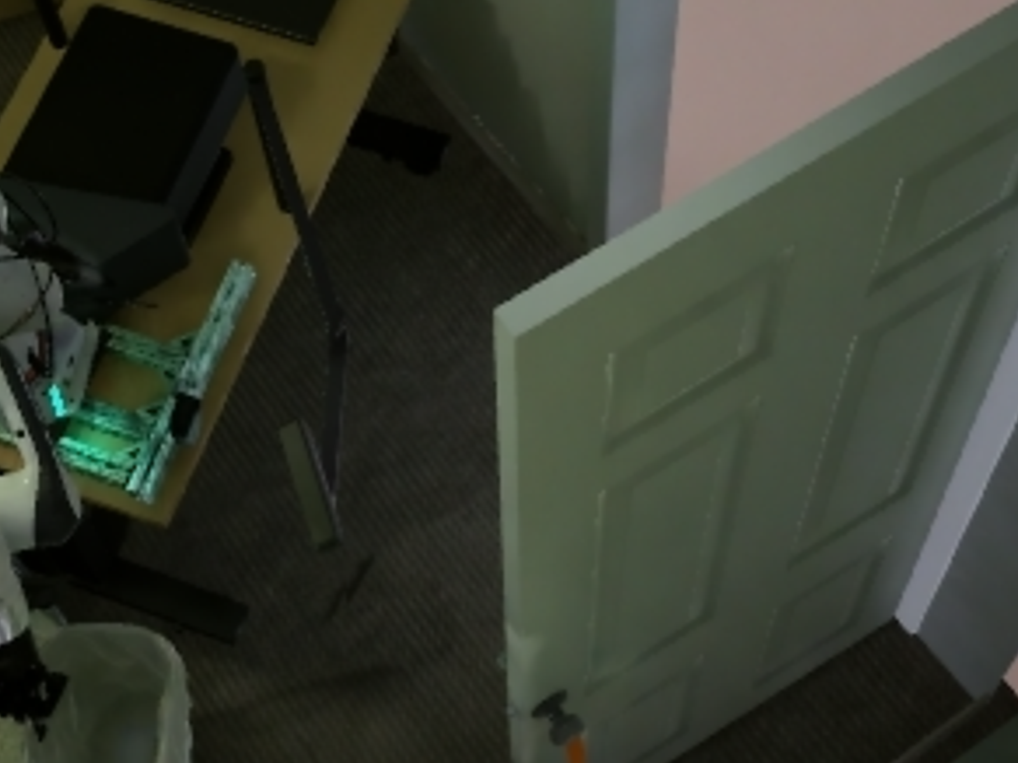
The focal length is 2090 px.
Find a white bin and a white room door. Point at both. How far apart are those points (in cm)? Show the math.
White bin: pixel (138, 715), depth ≈ 285.7 cm
White room door: pixel (764, 467), depth ≈ 263.5 cm
Offset in the image plane ≈ 88.0 cm
Depth offset = 285.7 - 263.5 = 22.2 cm
Total distance = sqrt(offset in the image plane^2 + depth offset^2) = sqrt(88.0^2 + 22.2^2) = 90.8 cm
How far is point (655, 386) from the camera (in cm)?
220.9
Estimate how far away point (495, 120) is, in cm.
421.2
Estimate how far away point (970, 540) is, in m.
3.303
